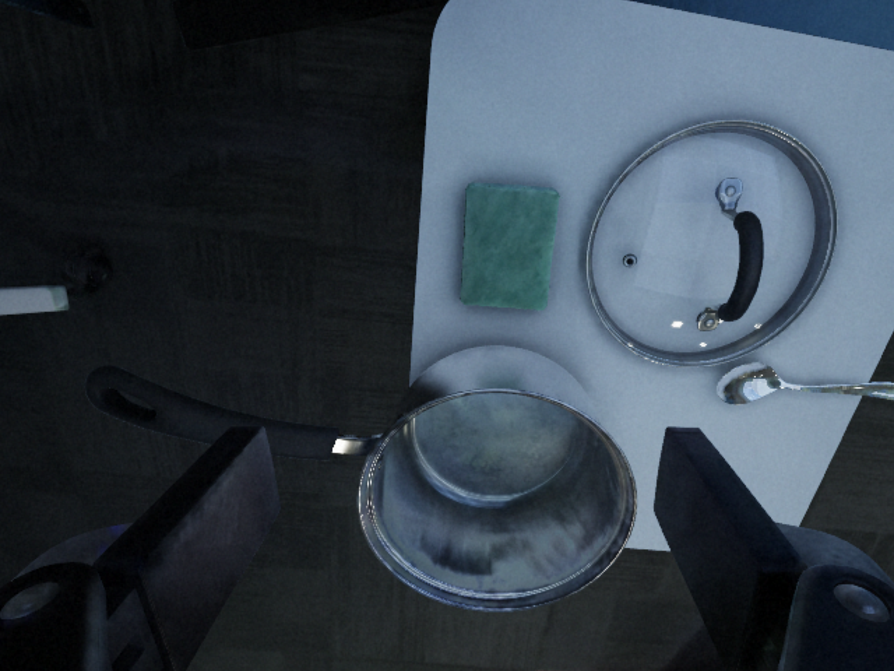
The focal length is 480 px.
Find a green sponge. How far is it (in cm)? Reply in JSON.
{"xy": [496, 238], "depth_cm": 31.9}
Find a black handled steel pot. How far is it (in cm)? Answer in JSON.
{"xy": [506, 475], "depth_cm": 40.8}
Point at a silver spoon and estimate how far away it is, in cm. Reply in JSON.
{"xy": [743, 386], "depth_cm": 37.6}
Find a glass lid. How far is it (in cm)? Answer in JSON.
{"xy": [665, 255], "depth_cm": 31.3}
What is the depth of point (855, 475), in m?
1.163
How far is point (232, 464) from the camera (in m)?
0.084
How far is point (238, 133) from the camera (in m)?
0.878
